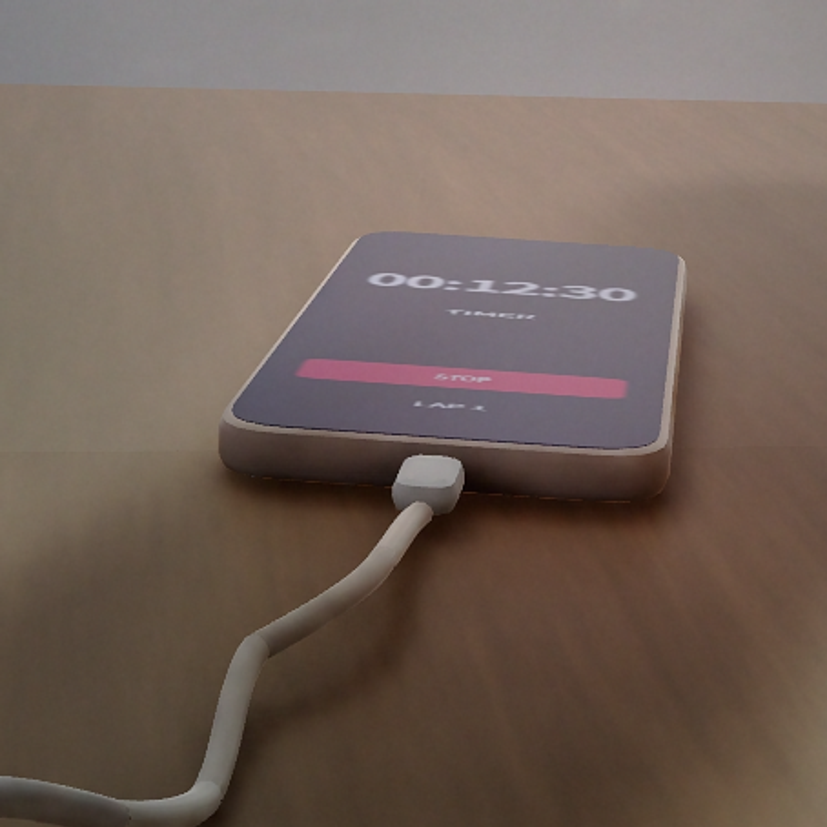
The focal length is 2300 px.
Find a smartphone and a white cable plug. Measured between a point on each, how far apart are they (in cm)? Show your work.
Smartphone: at (423, 330), depth ≈ 44.1 cm
White cable plug: at (445, 483), depth ≈ 36.0 cm
Gap in the image plane ≈ 2.9 cm
Depth gap = 44.1 − 36.0 = 8.1 cm
Straight-line distance = √(gap in the image plane² + depth gap²) = √(2.9² + 8.1²) = 8.6 cm
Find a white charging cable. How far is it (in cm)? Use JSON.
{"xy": [203, 795], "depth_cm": 25.3}
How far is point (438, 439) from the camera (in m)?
0.376
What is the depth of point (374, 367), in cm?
41.5
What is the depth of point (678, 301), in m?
0.478
